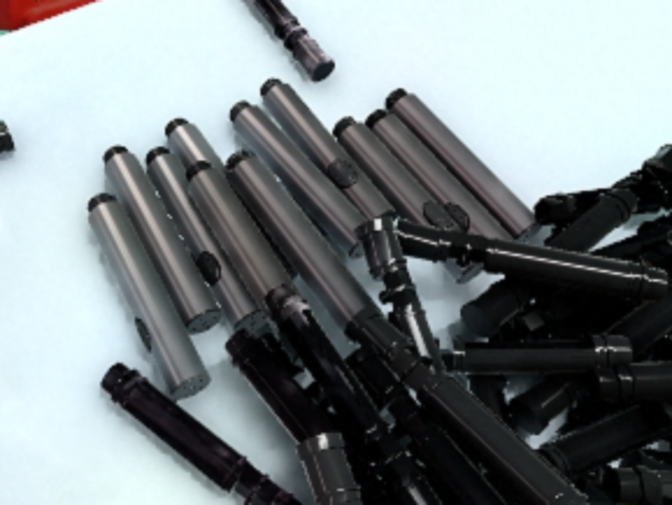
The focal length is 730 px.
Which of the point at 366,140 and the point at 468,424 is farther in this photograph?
the point at 366,140

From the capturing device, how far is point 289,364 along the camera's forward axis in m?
0.436

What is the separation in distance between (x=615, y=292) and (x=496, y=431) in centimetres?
12.9

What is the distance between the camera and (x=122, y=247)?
0.452 metres

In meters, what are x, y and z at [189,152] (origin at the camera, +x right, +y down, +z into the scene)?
(-0.104, -0.071, 0.508)

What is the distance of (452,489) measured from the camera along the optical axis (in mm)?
366

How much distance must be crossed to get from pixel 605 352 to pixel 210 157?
27.3 cm

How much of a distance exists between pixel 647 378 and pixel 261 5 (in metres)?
0.406

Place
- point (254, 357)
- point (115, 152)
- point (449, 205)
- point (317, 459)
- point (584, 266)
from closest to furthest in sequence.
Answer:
point (317, 459) < point (254, 357) < point (584, 266) < point (115, 152) < point (449, 205)

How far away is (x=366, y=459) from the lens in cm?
40.7

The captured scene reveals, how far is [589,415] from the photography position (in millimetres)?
462

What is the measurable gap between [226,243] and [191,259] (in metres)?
0.029

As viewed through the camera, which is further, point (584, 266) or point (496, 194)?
point (496, 194)

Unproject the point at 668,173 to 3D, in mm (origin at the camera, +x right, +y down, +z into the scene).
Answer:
(241, -60, 598)

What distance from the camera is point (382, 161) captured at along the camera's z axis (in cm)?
53.9

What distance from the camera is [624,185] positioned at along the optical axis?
58.1 centimetres

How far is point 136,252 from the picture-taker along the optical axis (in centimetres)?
45.3
